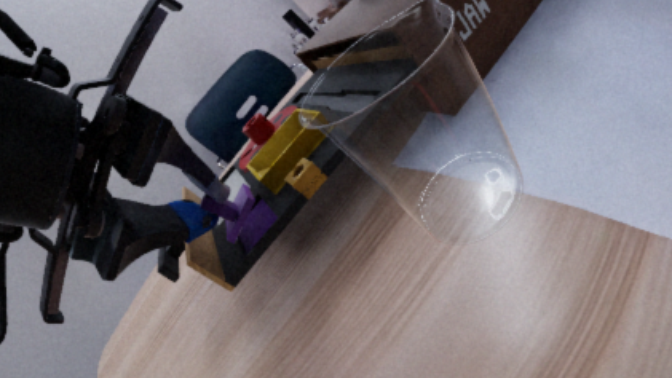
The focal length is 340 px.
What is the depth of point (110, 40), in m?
1.021
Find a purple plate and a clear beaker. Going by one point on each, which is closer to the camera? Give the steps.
Purple plate: at (235, 216), depth ≈ 19.4 cm
Clear beaker: at (455, 165), depth ≈ 11.8 cm
Depths: 11.8 < 19.4
Answer: clear beaker
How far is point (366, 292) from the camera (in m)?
0.186
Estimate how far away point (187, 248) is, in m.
0.204
